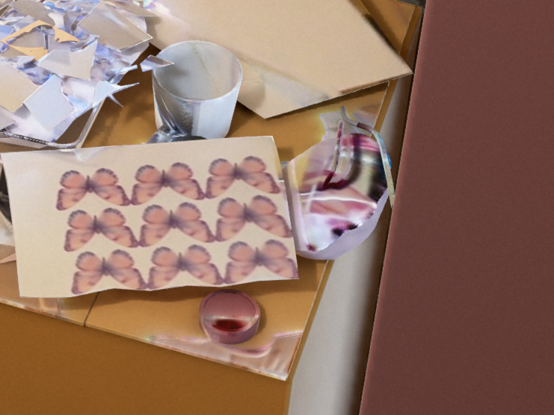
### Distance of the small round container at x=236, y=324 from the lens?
The estimated depth of the small round container at x=236, y=324 from the camera is 6.9 feet.

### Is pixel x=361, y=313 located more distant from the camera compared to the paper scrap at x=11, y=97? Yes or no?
yes

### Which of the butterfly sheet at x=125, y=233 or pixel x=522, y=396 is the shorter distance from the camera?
Between pixel x=522, y=396 and the butterfly sheet at x=125, y=233, the nearer to the camera turns out to be pixel x=522, y=396.

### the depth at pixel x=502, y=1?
The distance from the camera to pixel x=502, y=1 comes out to 3.4 feet.

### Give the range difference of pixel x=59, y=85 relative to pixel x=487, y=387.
Compared with pixel x=487, y=387, pixel x=59, y=85 is farther from the lens by 3.3 feet.

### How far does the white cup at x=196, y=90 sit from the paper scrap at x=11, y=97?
Measured in 3D, the distance from the paper scrap at x=11, y=97 to the white cup at x=196, y=90 is 0.6 feet.

